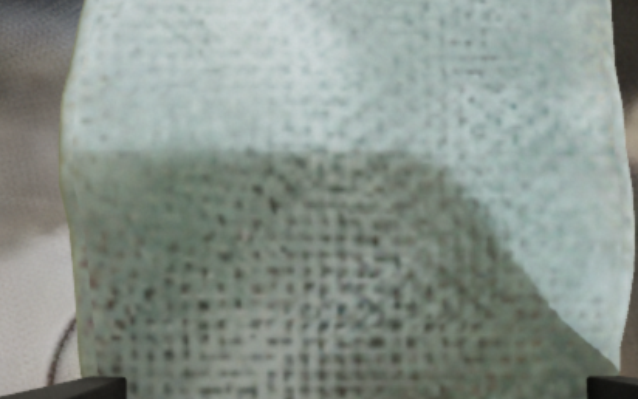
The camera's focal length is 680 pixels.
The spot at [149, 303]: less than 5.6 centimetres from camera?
no
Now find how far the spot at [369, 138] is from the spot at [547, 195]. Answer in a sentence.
The direct distance between the spot at [547, 195] and the spot at [369, 138] works out to 2.2 centimetres.
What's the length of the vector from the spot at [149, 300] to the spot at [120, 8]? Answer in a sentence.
The straight-line distance between the spot at [149, 300] and the spot at [120, 8] is 3.4 centimetres.
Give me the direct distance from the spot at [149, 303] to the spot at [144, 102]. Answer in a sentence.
The Euclidean distance from the spot at [149, 303] to the spot at [144, 102] measures 2.3 centimetres.
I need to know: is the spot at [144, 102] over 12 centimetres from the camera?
no
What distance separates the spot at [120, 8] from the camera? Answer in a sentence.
By my estimate, the spot at [120, 8] is 7.8 centimetres from the camera.
